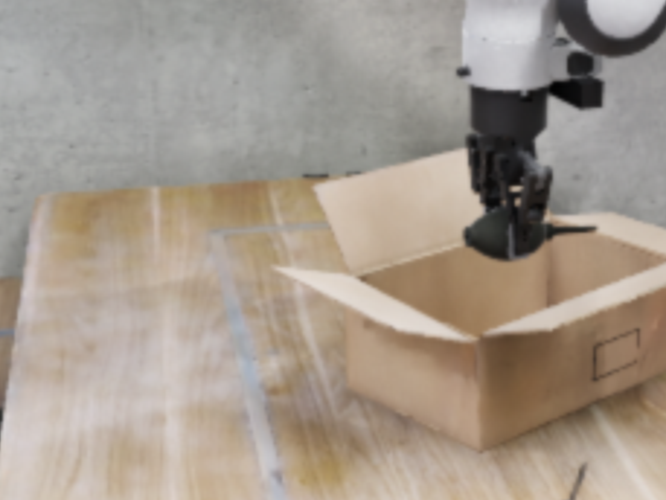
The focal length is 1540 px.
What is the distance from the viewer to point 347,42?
7.745 ft

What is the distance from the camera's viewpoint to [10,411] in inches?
66.46

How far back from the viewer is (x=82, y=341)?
73.04 inches

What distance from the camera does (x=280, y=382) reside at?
1731 mm

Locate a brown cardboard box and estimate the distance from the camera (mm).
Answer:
[565, 329], 1582 mm

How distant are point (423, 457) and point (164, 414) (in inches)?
11.66

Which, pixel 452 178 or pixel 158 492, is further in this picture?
pixel 452 178

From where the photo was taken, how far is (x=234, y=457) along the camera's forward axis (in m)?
1.568

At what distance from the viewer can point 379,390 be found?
1.661m

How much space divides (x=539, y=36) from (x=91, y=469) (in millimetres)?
615

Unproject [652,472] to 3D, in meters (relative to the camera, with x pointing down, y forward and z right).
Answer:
(0.221, 1.503, 0.318)

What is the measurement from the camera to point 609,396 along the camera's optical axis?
5.443ft

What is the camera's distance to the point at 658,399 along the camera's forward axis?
165.3 centimetres

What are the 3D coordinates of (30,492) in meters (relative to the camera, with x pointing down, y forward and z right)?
(0.236, 1.519, -0.292)

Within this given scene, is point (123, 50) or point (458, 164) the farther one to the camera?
point (123, 50)

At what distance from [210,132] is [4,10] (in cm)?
34.0

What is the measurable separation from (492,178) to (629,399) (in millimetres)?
327
